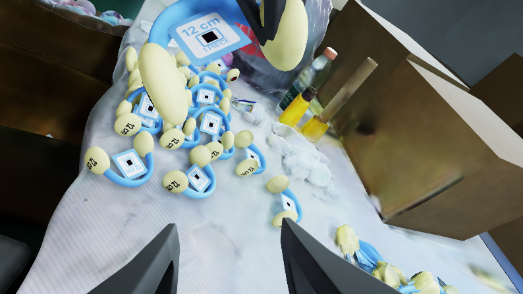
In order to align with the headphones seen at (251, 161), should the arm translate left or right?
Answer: Right.
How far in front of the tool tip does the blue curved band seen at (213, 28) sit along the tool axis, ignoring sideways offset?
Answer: Around 12.5 centimeters.
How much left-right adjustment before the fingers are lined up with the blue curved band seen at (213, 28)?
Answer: 0.6 centimeters left.
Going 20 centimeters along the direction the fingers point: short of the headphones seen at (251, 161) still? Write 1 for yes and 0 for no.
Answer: 1
